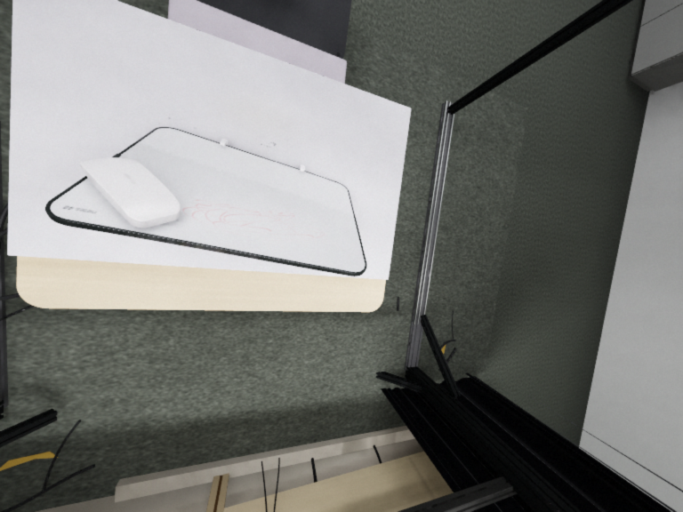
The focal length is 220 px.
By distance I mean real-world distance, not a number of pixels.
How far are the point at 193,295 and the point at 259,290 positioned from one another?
145 millimetres

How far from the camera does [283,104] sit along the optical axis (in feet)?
1.71

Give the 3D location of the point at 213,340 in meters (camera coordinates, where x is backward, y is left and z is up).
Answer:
(-1.151, 0.658, -0.433)

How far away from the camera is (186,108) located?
1.524 feet

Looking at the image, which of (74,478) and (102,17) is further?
(74,478)

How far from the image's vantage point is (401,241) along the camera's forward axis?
1447 millimetres

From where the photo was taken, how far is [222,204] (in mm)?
349

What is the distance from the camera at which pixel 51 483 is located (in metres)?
1.00

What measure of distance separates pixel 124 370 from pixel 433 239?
1806 millimetres

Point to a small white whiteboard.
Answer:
[232, 180]

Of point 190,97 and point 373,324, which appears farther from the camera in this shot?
point 373,324

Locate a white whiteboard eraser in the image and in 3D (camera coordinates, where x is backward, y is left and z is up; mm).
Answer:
[132,188], at (-267, 251, 81)

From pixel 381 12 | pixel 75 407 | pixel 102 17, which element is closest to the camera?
pixel 102 17

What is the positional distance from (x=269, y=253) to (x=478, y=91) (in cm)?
151.8

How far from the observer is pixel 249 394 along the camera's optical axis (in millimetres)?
1236

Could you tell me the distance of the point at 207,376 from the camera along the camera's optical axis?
3.803ft

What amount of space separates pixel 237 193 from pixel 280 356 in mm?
1134

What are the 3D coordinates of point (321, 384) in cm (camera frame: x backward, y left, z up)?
(-136.9, 12.3, -78.8)

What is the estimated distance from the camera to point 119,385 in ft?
3.42
